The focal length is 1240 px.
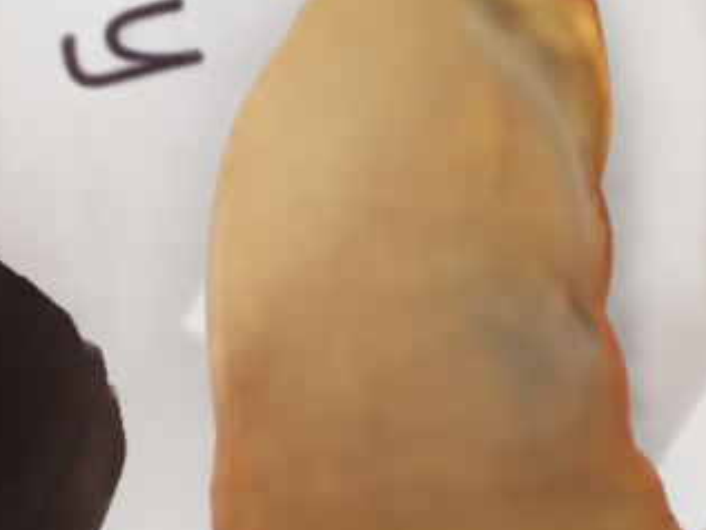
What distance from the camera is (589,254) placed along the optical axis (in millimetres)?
119

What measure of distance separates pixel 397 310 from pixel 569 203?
0.02m

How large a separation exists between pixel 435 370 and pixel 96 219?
0.06m

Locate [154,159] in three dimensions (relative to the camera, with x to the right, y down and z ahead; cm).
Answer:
(-2.4, -1.3, 15.1)

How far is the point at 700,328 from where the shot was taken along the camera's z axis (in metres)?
0.15

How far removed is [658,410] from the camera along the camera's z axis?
148 mm

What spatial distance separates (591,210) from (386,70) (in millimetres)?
24

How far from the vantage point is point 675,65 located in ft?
0.48

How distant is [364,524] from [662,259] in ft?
0.18

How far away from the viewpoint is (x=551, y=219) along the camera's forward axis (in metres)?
0.12

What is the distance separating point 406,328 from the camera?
0.378 feet

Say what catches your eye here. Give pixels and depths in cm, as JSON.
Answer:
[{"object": "curved tan food", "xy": [477, 442], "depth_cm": 11.4}]

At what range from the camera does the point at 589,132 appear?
0.12 m

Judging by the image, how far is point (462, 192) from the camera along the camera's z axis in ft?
0.39

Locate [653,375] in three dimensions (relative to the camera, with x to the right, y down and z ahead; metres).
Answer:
(0.036, 0.013, 0.148)
